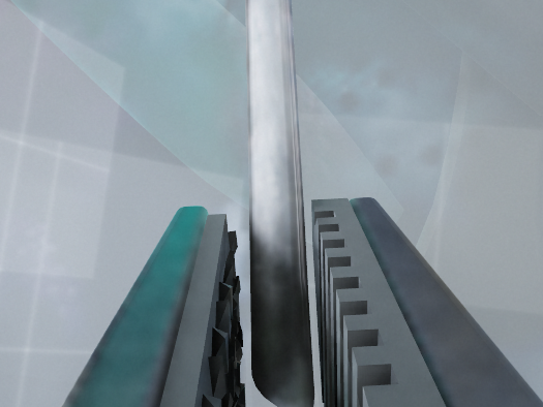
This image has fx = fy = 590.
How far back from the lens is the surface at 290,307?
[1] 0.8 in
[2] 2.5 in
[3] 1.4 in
[2] 2.5 in
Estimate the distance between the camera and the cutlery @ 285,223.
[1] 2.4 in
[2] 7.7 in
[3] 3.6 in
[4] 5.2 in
[1] 2.4 in
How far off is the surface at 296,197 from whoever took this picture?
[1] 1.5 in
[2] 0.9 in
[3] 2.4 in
[3] 2.4 in
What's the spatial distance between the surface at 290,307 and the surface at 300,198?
0.5 in
